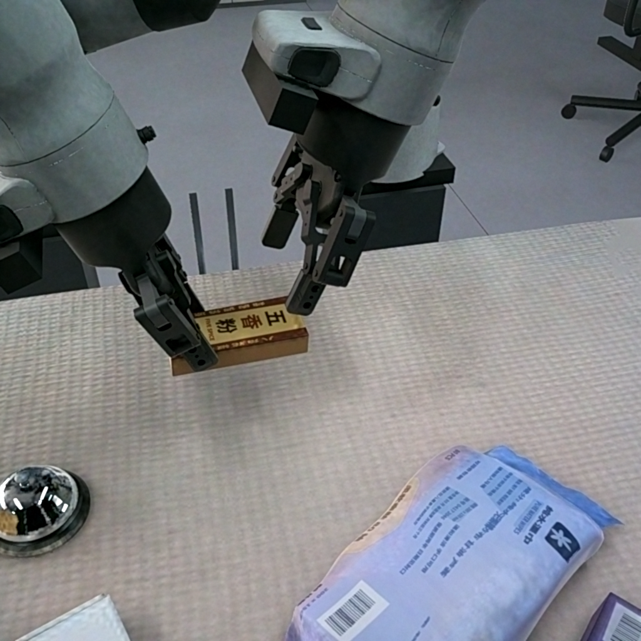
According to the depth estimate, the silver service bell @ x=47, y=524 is fifty-four centimetres from the camera.
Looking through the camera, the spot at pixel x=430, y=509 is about fifty-one centimetres away.
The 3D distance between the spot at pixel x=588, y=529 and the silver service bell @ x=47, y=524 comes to forty centimetres.
